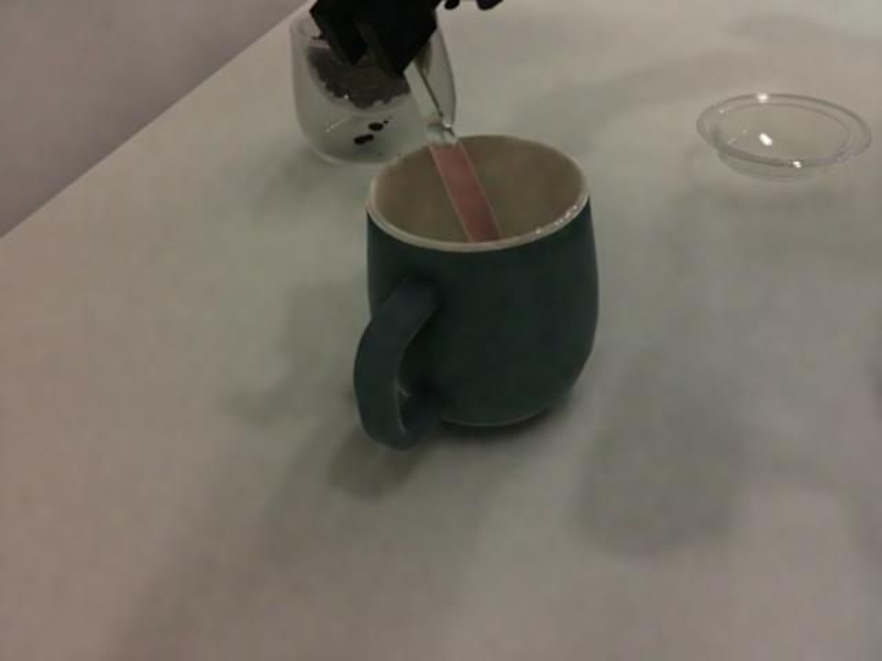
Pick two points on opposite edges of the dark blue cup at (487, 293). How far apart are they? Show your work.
True size: about 8.3 cm
Endpoints: (368, 293), (599, 293)
Size in pixels = 599 - 368 = 231 px
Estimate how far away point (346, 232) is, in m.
0.396
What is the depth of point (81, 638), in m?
0.226
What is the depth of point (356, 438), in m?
0.280
